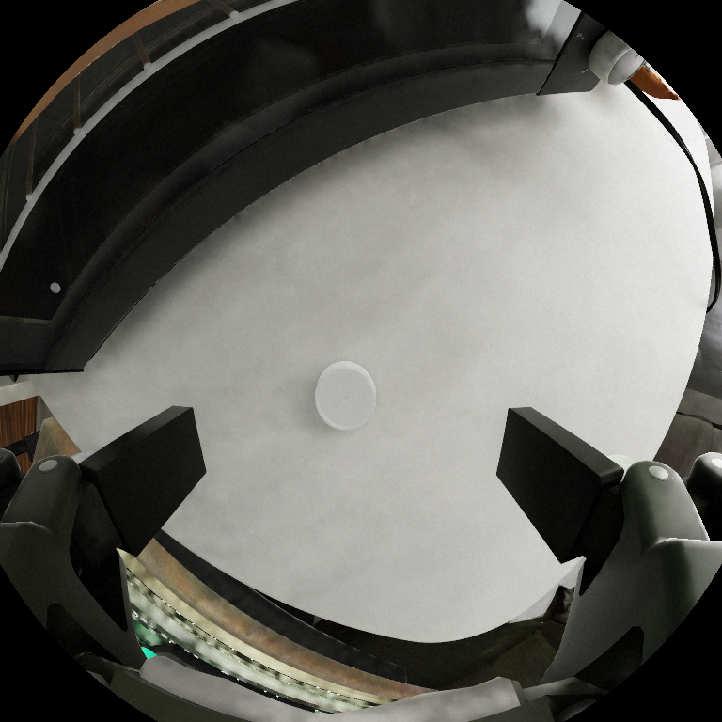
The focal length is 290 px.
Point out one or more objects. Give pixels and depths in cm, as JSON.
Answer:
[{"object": "white bottle lid", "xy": [349, 398], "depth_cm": 11.6}]

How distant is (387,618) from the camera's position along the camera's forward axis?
0.146 metres

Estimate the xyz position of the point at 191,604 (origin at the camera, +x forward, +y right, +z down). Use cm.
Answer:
(14.7, -14.4, 20.7)

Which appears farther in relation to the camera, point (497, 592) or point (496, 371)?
point (497, 592)

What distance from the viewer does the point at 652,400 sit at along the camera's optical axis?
0.127 m

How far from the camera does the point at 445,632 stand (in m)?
0.150

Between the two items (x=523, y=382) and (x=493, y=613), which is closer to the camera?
(x=523, y=382)

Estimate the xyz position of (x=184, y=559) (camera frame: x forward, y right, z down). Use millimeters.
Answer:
(183, -163, 184)

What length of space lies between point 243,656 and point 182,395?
25.6 cm

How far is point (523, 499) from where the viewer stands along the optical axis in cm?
5.6

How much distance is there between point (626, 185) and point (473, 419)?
0.200 metres

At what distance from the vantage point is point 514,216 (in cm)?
11.4

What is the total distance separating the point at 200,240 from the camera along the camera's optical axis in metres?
0.091

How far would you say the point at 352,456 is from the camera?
128mm

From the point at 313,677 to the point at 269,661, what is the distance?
0.192 ft

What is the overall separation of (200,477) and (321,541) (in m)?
0.098

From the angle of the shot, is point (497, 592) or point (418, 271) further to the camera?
point (497, 592)

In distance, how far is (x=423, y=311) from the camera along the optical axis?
120 mm
